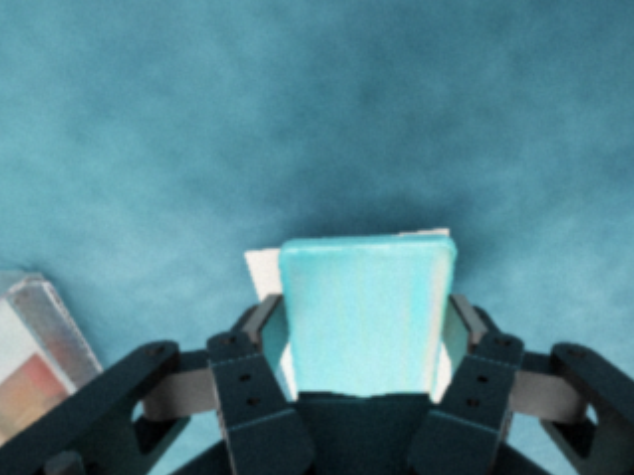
Depth to the surface at [259, 173], please. Report lengths in mm.
Answer:
143 mm
For this image, determine the depth of the surface at [277, 336]. Report lengths in mm.
Answer:
134 mm
the surface at [191, 440] or the surface at [277, 338] nearer to camera
Answer:
The surface at [277, 338]
Taking 29 mm as the threshold, is the surface at [474, 388] beyond it from the camera? True or false?
Answer:
True
Distance of the surface at [86, 247] from the lens (mm)?
Answer:
171 mm
What distance is the surface at [215, 40] from the camera at (mm)?
Answer:
123 mm
How far apart, point to point, are the surface at [191, 440] and the surface at [259, 173] (mm)?
Answer:
203 mm
What's the straight distance from the surface at [86, 247] over to the surface at [277, 338] (mm)?
Answer:
96 mm
